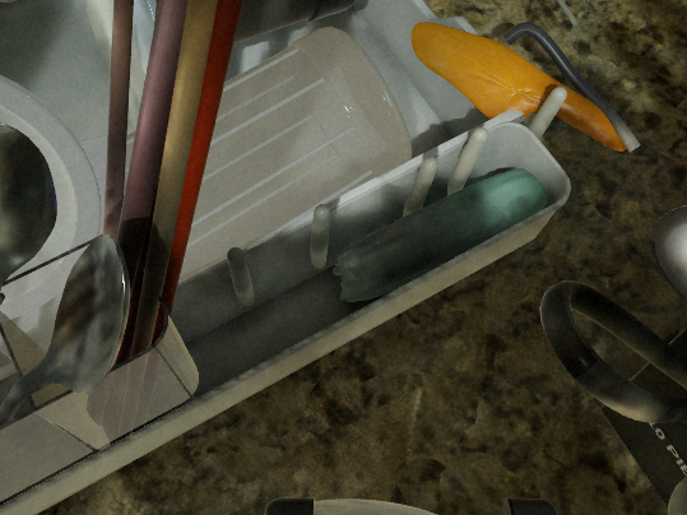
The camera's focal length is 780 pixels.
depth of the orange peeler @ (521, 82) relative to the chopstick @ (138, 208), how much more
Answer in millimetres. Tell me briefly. 133mm.
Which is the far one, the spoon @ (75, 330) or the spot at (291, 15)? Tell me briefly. The spot at (291, 15) is further away.
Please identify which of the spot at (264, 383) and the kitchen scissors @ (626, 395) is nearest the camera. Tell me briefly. The closer one is the kitchen scissors @ (626, 395).
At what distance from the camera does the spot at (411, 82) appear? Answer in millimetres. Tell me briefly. It's roughly 465mm from the lens.
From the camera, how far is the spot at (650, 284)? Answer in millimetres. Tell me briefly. It's roughly 427mm from the lens.
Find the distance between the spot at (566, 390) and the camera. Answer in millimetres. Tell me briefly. About 402mm from the camera.
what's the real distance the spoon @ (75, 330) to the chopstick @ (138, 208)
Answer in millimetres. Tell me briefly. Around 45mm, point to point.
